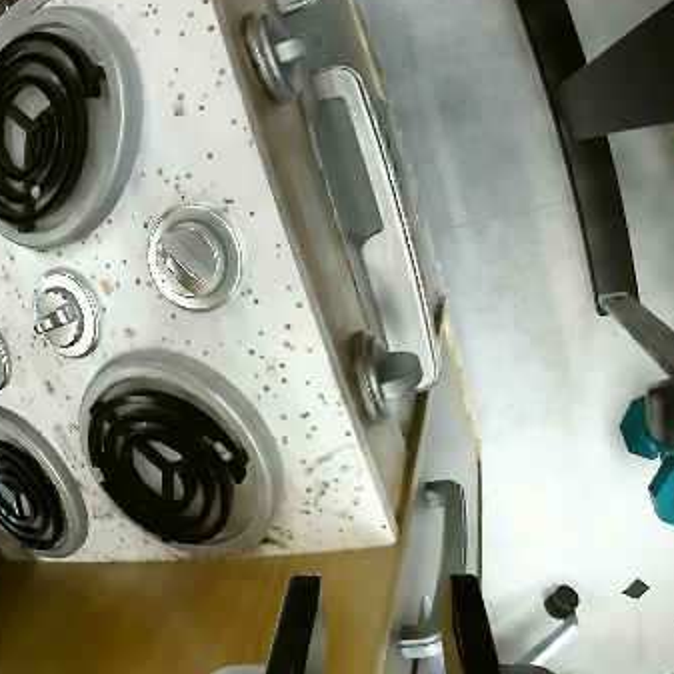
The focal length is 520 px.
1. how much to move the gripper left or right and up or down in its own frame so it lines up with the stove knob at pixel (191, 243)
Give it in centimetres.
It's 8.7 centimetres to the left and 7.7 centimetres up.
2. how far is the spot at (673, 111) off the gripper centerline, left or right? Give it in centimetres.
Maybe 19.6 centimetres to the right.
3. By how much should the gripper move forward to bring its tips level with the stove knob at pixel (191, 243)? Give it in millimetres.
About 132 millimetres along the axis.
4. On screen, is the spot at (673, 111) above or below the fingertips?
The spot at (673, 111) appears above the fingertips in the picture.
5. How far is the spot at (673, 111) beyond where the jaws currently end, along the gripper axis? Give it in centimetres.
The spot at (673, 111): 23.3 centimetres.
